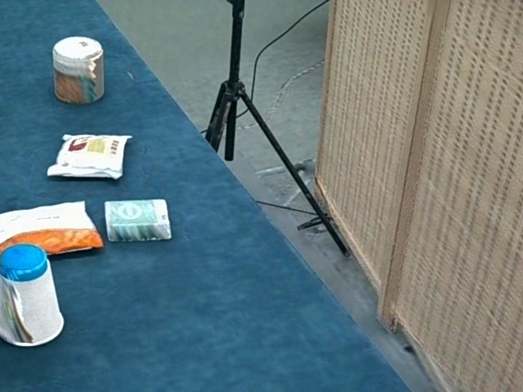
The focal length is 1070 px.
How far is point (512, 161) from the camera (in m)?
1.831
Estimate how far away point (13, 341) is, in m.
1.141
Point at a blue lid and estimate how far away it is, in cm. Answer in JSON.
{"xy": [25, 266], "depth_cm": 109.6}
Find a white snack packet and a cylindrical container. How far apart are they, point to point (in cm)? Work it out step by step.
White snack packet: at (102, 152), depth ≈ 140.9 cm
Cylindrical container: at (76, 81), depth ≈ 153.3 cm
Gap in the image plane ≈ 12.7 cm
Depth gap = 153.3 - 140.9 = 12.4 cm
Distance = √(gap in the image plane² + depth gap²) = √(12.7² + 12.4²) = 17.7 cm
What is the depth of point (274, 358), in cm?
114.4
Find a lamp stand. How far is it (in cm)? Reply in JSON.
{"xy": [223, 107], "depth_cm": 223.4}
